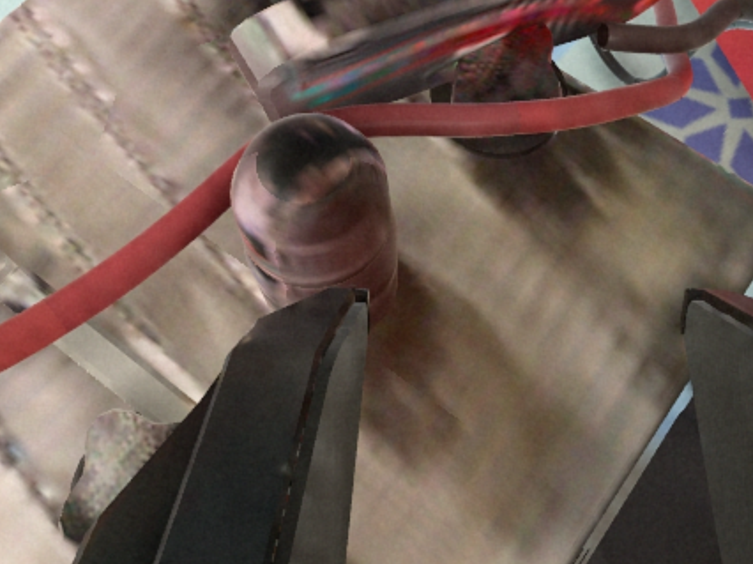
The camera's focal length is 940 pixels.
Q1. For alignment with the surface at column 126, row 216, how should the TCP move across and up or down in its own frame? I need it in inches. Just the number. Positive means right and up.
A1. -2.5, -0.5

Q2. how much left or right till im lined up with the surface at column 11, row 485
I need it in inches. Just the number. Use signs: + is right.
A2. -2.9

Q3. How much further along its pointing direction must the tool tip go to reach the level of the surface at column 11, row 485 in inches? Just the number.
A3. 0.4

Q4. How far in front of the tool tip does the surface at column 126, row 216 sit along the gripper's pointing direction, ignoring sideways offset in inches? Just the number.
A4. 1.8

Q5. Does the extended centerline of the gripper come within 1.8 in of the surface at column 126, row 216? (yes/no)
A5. no

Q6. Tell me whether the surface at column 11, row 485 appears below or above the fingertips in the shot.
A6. below

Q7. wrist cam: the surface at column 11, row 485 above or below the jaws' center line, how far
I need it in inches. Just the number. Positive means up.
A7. -1.5

